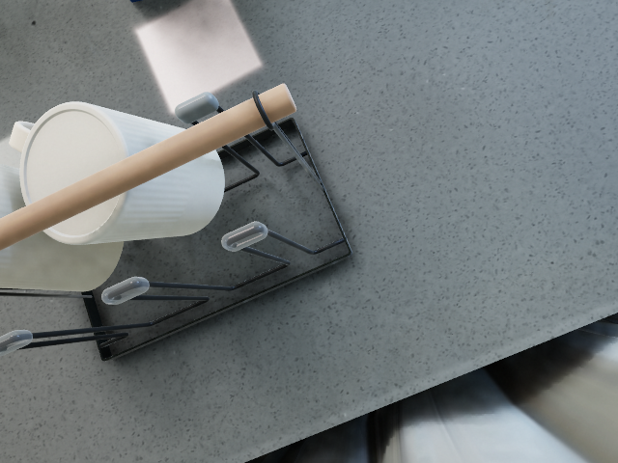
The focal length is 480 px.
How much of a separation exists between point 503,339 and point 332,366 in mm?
131

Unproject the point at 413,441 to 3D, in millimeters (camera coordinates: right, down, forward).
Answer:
(74, 149, 342)

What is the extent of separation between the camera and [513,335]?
35.8 centimetres

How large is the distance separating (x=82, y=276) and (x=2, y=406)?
0.185 meters

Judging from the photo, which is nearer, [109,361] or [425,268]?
[425,268]

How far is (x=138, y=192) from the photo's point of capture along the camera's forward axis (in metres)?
0.267

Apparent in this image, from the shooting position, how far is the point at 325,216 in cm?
39.8

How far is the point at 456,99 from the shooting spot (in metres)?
0.392

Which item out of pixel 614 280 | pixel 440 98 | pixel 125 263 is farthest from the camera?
pixel 125 263

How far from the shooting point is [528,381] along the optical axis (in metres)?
0.425

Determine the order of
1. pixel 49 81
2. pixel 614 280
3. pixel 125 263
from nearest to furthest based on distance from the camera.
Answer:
pixel 614 280
pixel 125 263
pixel 49 81

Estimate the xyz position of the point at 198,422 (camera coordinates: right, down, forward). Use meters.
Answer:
(-0.090, 0.155, 0.394)

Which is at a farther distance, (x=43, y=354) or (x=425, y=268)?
(x=43, y=354)

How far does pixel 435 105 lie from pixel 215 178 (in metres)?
0.189

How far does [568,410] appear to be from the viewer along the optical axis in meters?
0.329

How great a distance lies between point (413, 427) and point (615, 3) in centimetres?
37.1

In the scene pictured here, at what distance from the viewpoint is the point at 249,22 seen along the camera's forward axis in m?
0.437

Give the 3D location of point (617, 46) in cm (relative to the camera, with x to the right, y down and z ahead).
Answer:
(24.1, -14.4, 37.4)

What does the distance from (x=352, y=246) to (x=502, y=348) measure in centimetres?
13.6

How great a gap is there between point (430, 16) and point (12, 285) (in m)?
0.376

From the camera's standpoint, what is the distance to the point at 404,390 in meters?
0.367

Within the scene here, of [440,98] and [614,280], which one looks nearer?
[614,280]

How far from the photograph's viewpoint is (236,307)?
1.317ft
